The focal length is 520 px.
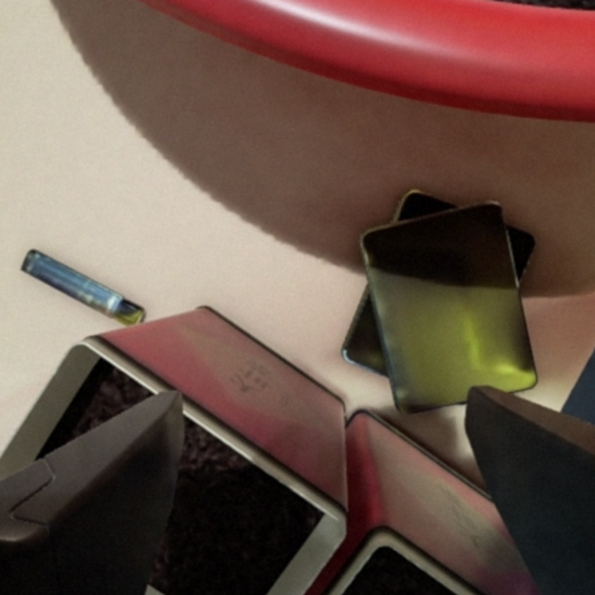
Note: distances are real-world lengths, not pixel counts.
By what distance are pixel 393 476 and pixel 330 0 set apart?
8.29 inches

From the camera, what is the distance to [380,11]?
0.14 metres

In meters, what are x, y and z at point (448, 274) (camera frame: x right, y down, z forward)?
(0.097, -0.014, 0.334)

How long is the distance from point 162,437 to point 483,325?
0.28 meters

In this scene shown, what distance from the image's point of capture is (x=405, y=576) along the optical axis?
22.0 centimetres

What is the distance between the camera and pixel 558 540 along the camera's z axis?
0.255ft

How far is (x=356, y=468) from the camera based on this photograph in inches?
10.60

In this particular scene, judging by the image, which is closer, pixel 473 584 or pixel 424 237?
pixel 473 584

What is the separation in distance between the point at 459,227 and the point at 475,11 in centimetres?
20.2

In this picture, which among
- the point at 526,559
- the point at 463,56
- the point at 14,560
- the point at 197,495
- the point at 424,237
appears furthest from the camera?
the point at 424,237

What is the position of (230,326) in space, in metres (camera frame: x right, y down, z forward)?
(-0.045, 0.020, 0.356)

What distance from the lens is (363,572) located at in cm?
22.2

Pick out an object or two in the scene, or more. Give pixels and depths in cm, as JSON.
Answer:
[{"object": "blue lighter", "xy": [82, 286], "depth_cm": 36.5}]

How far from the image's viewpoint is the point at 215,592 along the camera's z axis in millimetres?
230

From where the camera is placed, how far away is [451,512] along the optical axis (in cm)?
26.6

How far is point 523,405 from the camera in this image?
9.2 cm

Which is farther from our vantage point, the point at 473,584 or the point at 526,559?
the point at 473,584

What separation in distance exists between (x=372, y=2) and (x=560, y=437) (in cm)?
12.1
